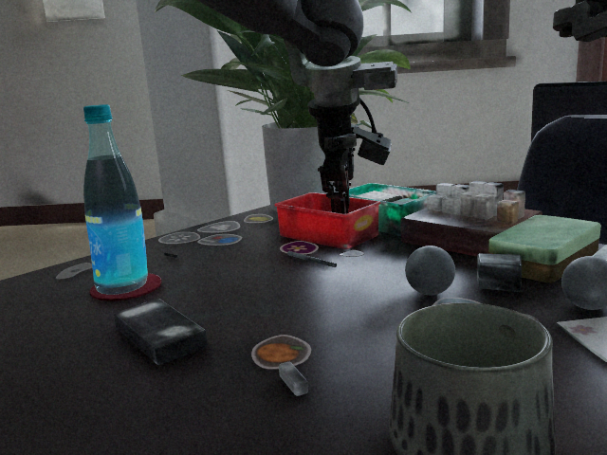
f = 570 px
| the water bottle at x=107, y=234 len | 21 cm. |
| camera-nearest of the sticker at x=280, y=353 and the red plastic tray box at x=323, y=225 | The sticker. |
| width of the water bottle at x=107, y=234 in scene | 6 cm. |
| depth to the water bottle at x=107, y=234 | 69 cm. |
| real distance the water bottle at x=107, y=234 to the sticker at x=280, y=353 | 28 cm. |
